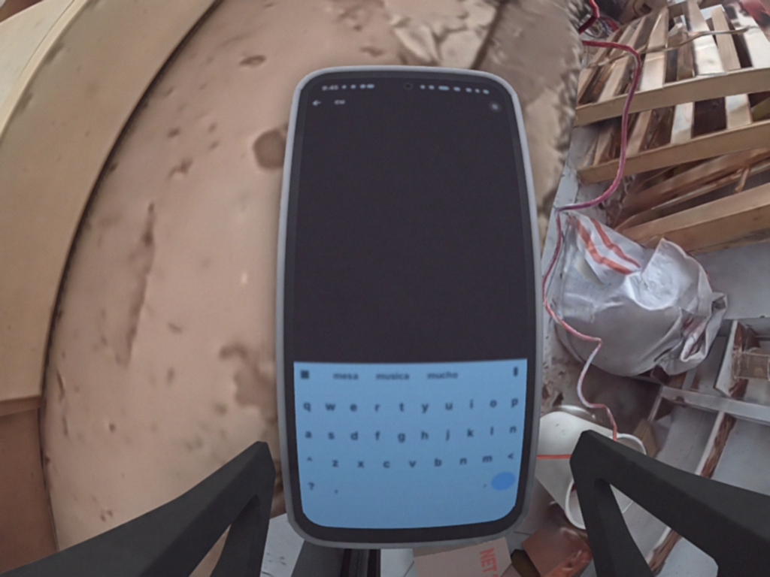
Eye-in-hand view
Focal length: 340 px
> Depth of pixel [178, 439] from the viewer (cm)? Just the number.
10.4
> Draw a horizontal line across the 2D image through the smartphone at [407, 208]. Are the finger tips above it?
no
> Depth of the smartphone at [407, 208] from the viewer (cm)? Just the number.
10.1
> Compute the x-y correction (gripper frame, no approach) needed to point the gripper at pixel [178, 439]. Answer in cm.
9.2 to the left, 1.6 down
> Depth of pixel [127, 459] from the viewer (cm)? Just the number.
10.3
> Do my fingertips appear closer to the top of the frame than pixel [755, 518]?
yes
